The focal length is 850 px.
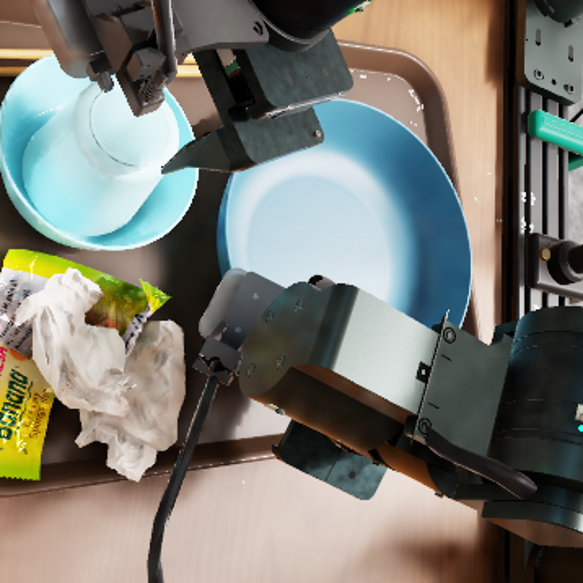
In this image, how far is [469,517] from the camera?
2.113 feet

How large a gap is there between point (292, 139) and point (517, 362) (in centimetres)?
14.2

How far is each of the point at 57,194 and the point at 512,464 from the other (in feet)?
0.997

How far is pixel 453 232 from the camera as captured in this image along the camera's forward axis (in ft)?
2.065

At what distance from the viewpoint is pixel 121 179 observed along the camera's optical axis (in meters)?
0.452

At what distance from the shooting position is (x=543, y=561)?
616 mm

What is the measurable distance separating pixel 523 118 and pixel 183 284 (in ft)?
1.153

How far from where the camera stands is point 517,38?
74.3 centimetres

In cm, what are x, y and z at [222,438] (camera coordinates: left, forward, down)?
(4.5, 54.6, 9.6)

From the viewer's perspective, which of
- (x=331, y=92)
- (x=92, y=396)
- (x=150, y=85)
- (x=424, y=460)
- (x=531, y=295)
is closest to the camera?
(x=150, y=85)

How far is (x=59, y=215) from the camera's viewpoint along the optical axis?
0.501 meters

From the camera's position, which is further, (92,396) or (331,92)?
(92,396)

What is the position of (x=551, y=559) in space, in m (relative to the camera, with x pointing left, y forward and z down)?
(-0.190, 0.611, 0.196)

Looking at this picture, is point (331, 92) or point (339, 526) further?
point (339, 526)

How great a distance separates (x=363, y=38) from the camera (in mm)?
681

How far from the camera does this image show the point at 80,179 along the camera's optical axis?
46.2cm

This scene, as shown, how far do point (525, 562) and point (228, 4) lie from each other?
18.49 inches

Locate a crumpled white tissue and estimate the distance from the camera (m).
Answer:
[61,326], 0.468 m
